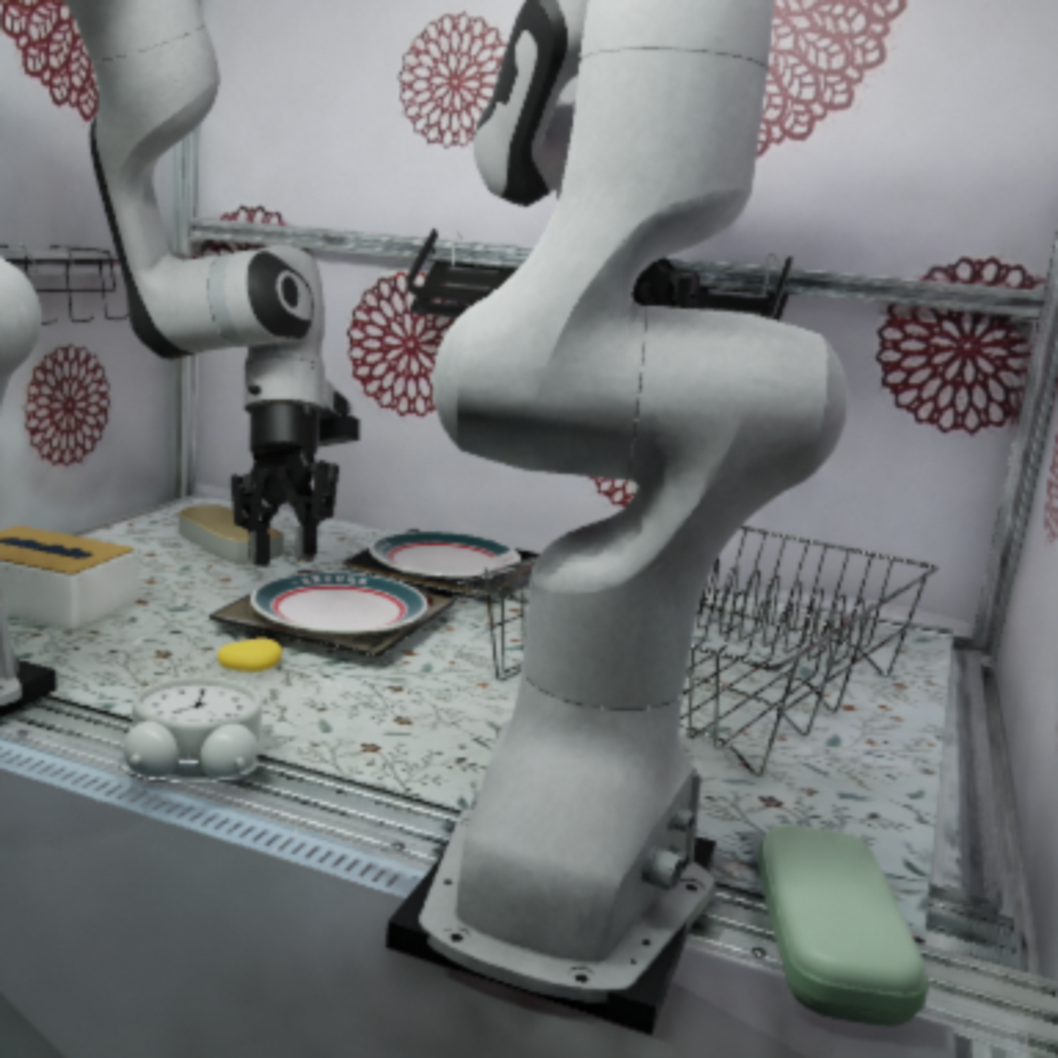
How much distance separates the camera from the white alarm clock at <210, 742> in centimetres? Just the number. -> 87.1
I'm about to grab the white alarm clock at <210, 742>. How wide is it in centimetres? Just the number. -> 10.4
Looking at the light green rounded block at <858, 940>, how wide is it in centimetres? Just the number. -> 8.4
